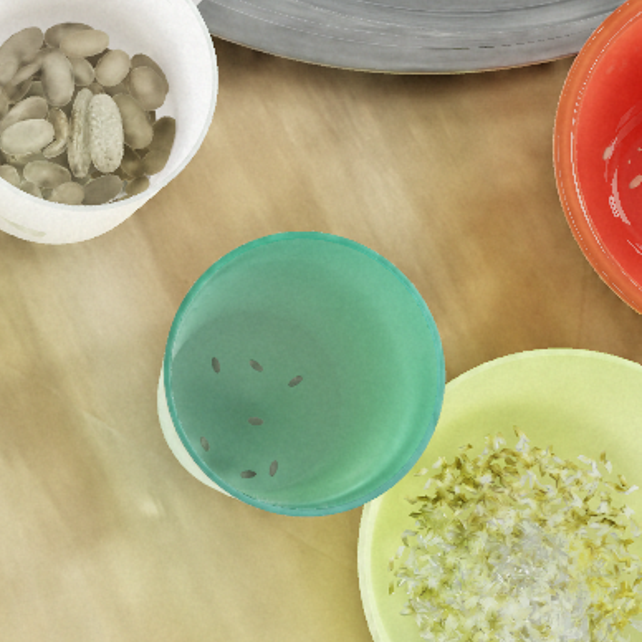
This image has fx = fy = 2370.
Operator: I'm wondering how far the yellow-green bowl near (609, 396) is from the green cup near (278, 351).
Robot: 9.7 centimetres
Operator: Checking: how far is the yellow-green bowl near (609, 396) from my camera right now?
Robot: 69.0 centimetres
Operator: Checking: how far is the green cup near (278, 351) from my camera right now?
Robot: 70.5 centimetres
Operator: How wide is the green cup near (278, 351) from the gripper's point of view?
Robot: 7.5 centimetres
